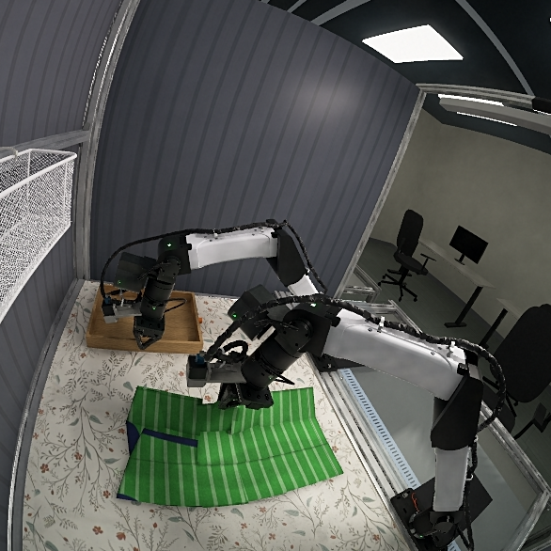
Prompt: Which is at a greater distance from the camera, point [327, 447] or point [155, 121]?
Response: point [155, 121]

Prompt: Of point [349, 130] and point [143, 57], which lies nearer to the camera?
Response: point [143, 57]

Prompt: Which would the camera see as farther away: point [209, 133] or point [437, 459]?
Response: point [209, 133]

